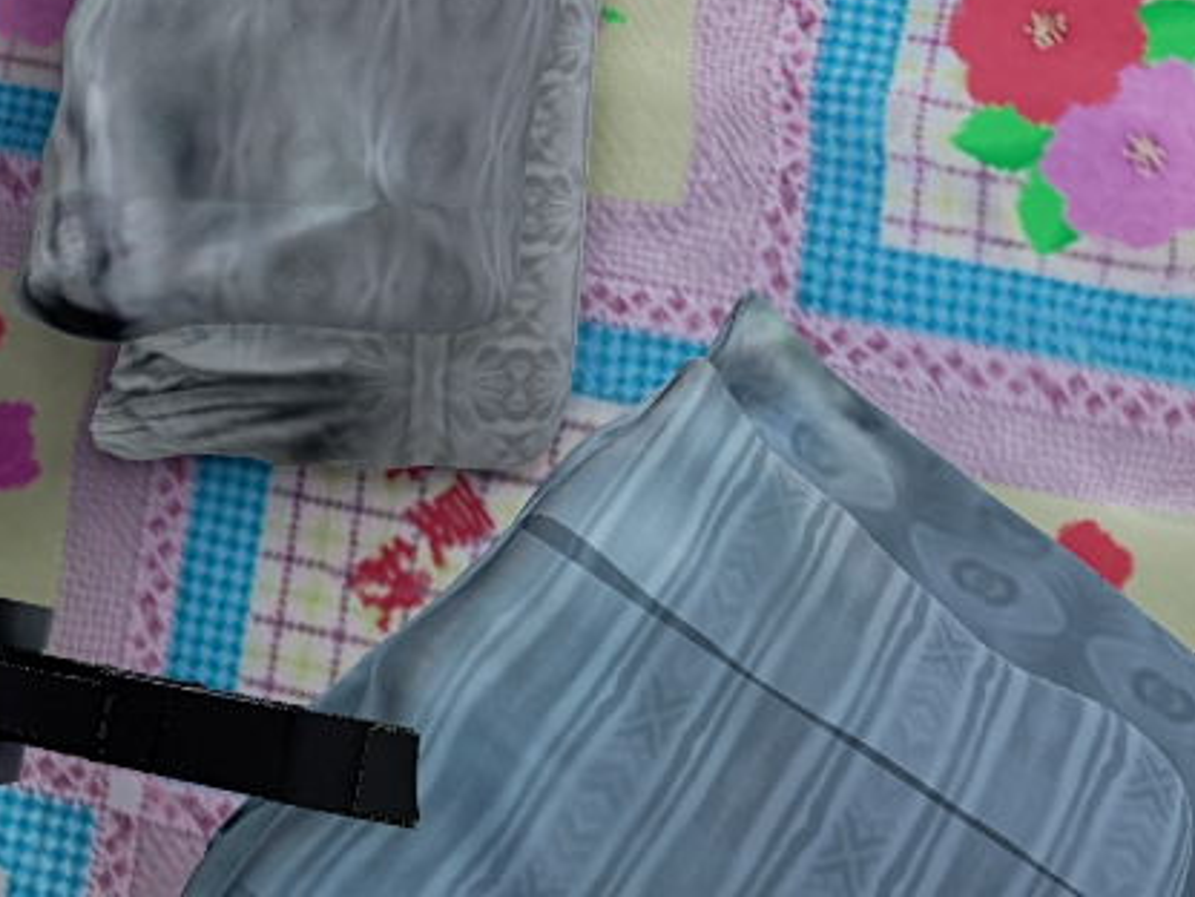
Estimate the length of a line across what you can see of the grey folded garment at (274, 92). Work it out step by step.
True span ≈ 21.6 cm
Edge pixels: (63, 78), (591, 113)
Span in the image = √((591 − 63)² + (113 − 78)²) = 529 px
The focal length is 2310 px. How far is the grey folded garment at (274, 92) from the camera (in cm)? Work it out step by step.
Distance from the camera = focal length × true span / span in the image = 2310 × 21.6 / 529 = 94.3 cm
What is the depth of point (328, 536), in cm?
95.2
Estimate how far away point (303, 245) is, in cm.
91.4
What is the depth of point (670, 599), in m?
0.651
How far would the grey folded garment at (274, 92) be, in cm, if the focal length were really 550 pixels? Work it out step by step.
Distance from the camera = focal length × true span / span in the image = 550 × 21.6 / 529 = 22.5 cm
